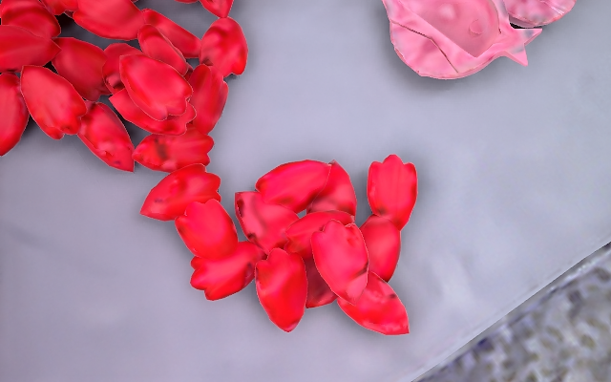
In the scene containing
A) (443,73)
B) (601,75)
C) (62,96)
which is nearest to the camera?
(62,96)

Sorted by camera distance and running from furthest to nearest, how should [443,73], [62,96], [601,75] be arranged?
[601,75] > [443,73] > [62,96]

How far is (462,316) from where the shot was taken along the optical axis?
20.3cm

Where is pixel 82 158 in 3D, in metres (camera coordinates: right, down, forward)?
(-0.056, -0.008, 0.206)

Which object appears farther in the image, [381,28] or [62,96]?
[381,28]

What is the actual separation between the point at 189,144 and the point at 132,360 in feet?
0.179

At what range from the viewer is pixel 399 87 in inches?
8.85

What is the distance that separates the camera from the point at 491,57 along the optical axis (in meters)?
0.211

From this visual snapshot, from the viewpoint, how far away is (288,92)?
22.0 cm

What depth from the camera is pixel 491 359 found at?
20.1 cm

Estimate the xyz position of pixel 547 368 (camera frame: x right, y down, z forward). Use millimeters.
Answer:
(60, 44, 202)

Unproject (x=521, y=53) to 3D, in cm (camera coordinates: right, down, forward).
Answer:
(5.5, -3.5, 20.9)

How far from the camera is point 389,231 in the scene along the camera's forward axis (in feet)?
0.661

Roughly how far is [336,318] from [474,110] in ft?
0.233

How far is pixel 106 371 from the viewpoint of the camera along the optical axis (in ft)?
0.616

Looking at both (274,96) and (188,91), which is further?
(274,96)

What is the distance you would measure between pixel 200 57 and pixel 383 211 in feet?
0.204

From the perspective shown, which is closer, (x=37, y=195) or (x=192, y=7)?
(x=37, y=195)

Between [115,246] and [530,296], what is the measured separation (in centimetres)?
10.4

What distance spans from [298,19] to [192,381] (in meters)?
0.103

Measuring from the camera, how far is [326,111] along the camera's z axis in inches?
8.63

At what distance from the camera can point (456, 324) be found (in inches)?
7.95

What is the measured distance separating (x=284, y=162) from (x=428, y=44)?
0.050 meters
